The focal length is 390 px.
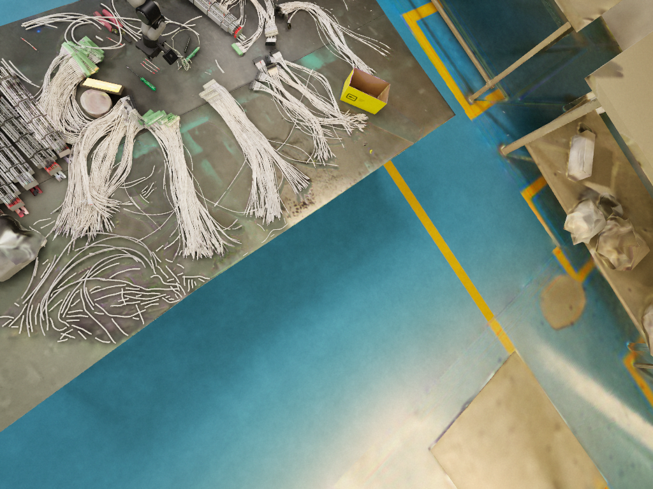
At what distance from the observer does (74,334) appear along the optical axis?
1354 millimetres

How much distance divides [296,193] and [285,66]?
61.0 centimetres

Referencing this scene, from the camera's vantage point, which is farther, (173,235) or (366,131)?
(366,131)

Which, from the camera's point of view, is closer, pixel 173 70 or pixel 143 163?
pixel 143 163

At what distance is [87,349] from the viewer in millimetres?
1358

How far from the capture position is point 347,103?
1.922 metres

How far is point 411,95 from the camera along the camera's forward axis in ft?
6.796

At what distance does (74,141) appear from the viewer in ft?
4.740

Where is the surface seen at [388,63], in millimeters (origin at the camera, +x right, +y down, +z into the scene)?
(328, -954, 2058)

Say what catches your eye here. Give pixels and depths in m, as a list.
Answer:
- terminal strip [15, 203]: 1.323 m
- white wire harness [345, 48]: 1.963 m
- white wires [125, 121]: 1.516 m
- white wire harnesses [86, 58]: 1.490 m

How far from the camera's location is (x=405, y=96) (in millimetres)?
2056

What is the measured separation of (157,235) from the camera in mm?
1506

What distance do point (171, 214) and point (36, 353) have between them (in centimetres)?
64.2

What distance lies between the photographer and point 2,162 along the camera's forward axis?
134.0 centimetres

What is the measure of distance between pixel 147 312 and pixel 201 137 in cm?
74.0

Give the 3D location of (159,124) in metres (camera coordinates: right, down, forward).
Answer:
(-0.661, -0.476, 1.545)

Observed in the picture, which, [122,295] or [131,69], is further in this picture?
[131,69]

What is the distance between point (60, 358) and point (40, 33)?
4.016 ft
